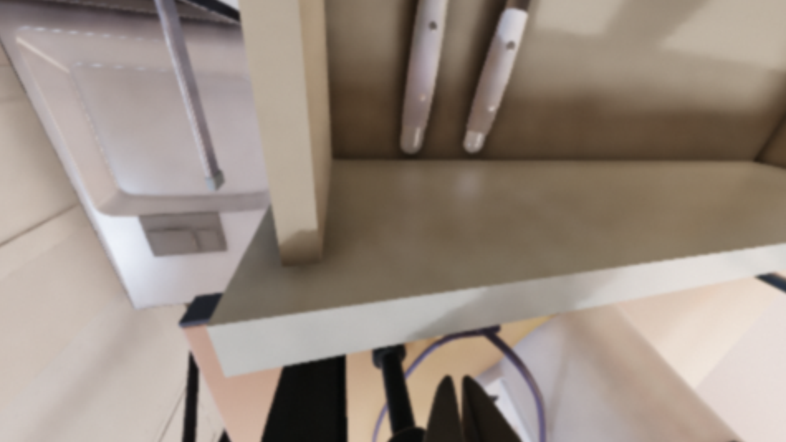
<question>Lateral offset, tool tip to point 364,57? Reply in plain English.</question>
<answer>In the left-right direction, point 364,57 is displaced from the claw by 3.9 cm left.</answer>
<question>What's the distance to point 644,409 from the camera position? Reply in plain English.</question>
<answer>The distance from the camera to point 644,409 comes out to 14.9 cm.</answer>
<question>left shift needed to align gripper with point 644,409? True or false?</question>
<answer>false</answer>
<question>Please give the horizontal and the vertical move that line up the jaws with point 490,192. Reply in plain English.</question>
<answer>The in-plane displacement between the gripper axis and point 490,192 amounts to 2.6 cm right and 6.0 cm up.</answer>
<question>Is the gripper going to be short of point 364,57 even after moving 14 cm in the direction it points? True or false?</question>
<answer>false</answer>
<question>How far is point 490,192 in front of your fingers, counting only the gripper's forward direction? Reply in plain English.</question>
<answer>Depth-wise, along the approach, point 490,192 lies in front of the fingers by 5.4 cm.</answer>
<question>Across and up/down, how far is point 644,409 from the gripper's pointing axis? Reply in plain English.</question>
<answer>To line the gripper up with point 644,409 in its own frame, it should move 12.5 cm right and 7.1 cm down.</answer>
